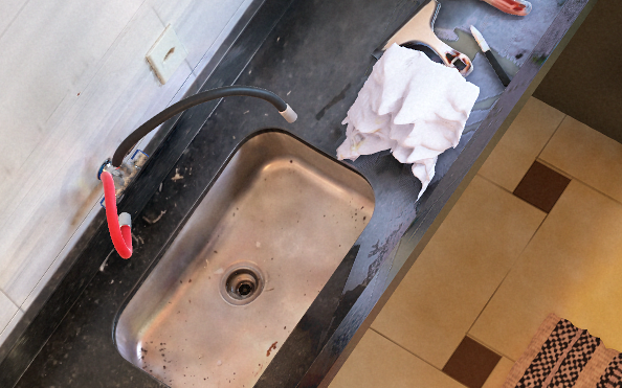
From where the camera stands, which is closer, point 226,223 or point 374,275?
point 374,275

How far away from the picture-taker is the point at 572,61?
497.6 centimetres

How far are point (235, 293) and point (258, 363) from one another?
0.603 ft

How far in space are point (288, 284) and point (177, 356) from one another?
0.270 metres

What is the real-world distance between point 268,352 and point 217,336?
0.119 metres

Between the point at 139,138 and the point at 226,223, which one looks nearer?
the point at 139,138

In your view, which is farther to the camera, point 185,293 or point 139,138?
point 185,293

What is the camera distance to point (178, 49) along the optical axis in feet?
14.197

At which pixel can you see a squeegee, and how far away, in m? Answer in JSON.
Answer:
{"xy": [423, 27], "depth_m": 4.487}

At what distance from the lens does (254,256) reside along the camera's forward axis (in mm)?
4583

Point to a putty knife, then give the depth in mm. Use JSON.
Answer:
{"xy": [508, 5], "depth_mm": 4459}

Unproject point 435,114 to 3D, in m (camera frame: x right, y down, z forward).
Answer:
(0.246, -0.158, 4.370)

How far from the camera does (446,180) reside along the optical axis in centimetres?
433.7

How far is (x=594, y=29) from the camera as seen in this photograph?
4.720 m

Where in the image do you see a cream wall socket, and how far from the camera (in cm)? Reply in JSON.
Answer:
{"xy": [171, 45], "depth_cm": 429.8}

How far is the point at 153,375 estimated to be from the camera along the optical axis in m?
4.503

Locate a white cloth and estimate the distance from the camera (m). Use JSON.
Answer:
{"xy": [425, 91], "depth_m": 4.379}

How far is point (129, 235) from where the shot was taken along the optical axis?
4226 mm

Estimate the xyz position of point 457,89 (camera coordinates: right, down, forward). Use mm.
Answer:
(291, -208, 4387)

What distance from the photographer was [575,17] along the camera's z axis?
4.410 meters

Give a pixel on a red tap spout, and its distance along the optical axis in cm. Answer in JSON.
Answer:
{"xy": [119, 224], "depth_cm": 426.0}

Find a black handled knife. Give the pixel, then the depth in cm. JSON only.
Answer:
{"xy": [490, 58], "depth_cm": 443.2}

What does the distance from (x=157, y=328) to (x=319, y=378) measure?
0.464 metres
